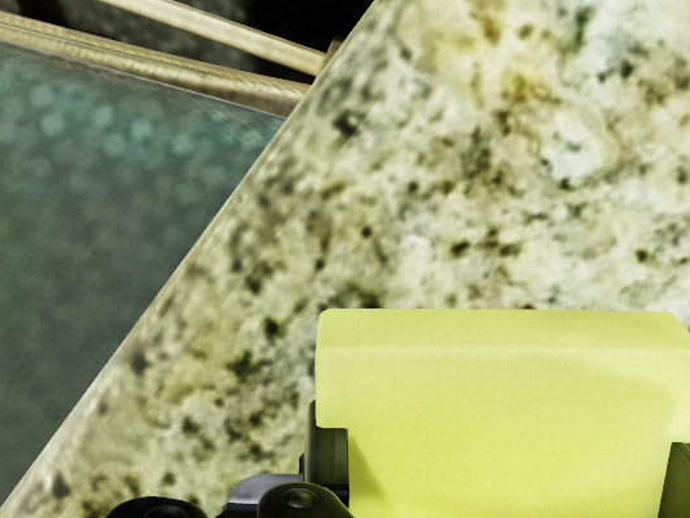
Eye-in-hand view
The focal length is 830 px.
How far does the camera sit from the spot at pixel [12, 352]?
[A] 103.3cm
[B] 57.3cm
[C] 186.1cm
B

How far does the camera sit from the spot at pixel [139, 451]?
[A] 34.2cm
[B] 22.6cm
B

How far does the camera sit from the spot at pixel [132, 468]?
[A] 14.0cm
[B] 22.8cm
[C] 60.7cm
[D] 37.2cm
B

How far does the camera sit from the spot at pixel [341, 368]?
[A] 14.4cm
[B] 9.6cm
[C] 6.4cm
A

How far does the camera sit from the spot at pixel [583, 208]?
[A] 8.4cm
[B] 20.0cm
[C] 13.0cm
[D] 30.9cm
B

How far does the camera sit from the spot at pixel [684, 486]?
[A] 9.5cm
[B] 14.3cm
B

